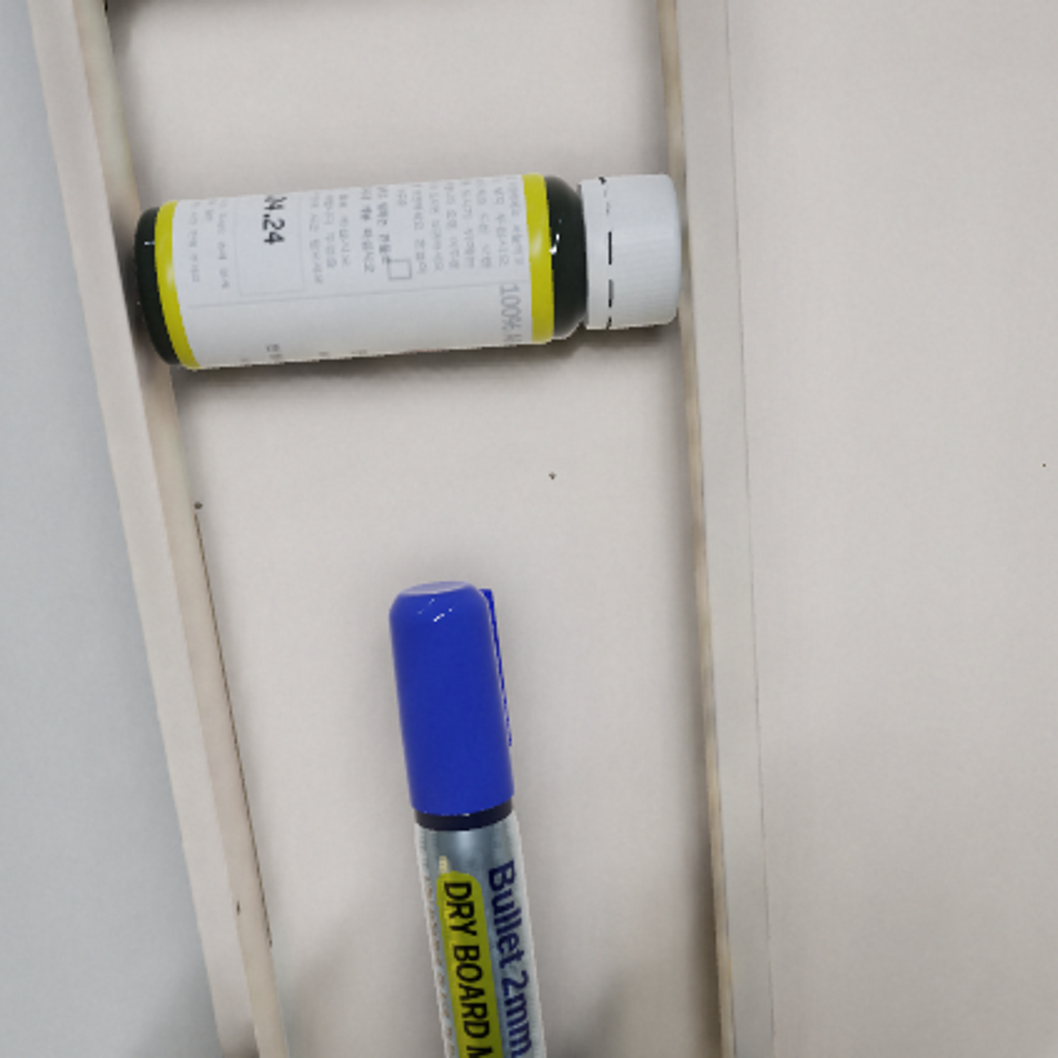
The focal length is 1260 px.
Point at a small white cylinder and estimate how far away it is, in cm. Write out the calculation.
Location: (275, 265)
Opposite edges: (137, 288), (585, 254)
Apparent size = sqrt((585 - 137)^2 + (288 - 254)^2) = 449 px
True size ≈ 6.4 cm
Depth = focal length * true size / apparent size = 1260 * 6.4 / 449 = 18.0 cm
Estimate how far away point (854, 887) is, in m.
0.231
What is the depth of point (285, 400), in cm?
20.7
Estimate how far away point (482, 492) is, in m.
0.212
